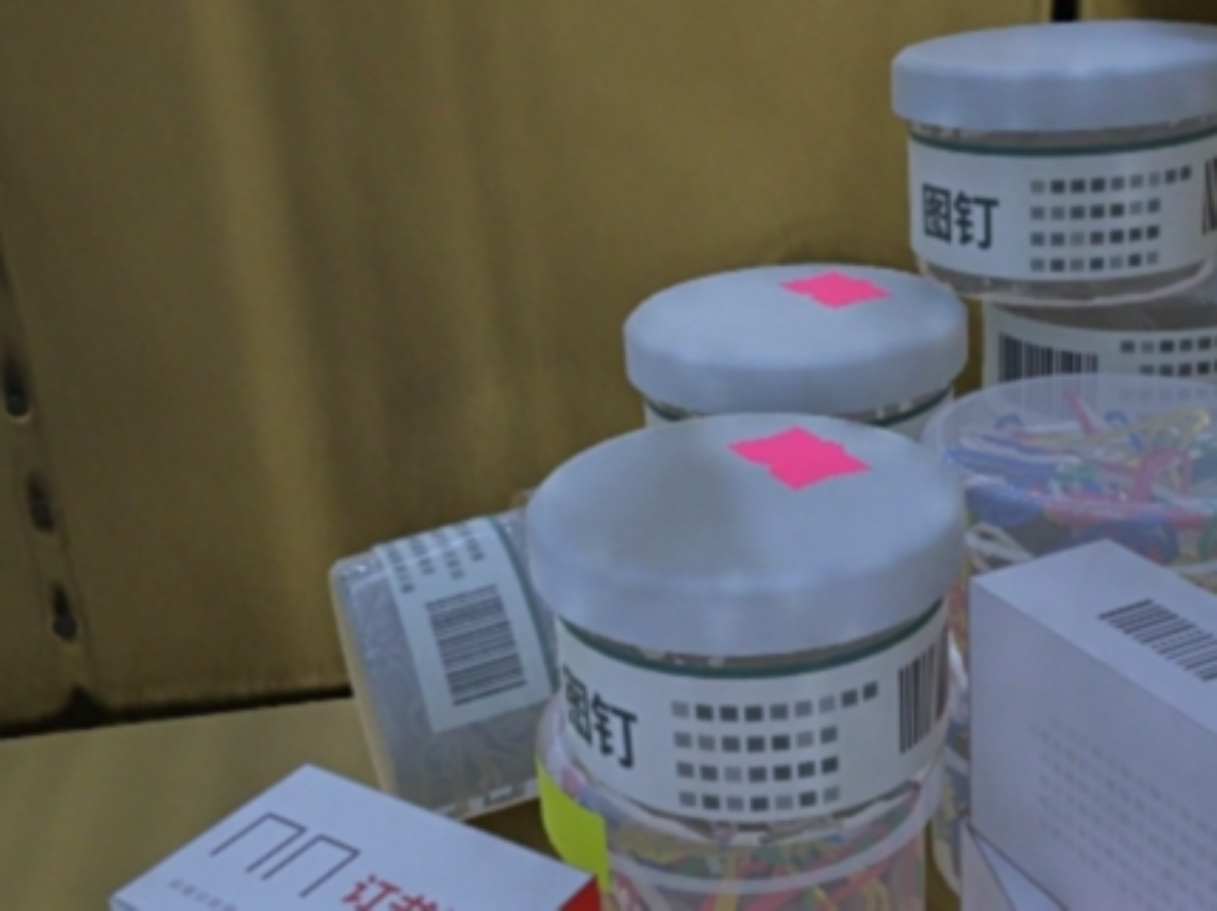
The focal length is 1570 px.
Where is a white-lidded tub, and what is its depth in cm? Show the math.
Pixel: (1054, 247)
Edge pixels: (1070, 130), (1076, 305)
Size in the image = sqrt((1076 - 1070)**2 + (305 - 130)**2) = 175 px
Physical size ~ 2.8 cm
Distance from the camera = focal length * physical size / size in the image = 1570 * 2.8 / 175 = 25.1 cm
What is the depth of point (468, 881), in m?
0.197
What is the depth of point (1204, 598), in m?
0.177
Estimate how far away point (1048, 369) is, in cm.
26.7
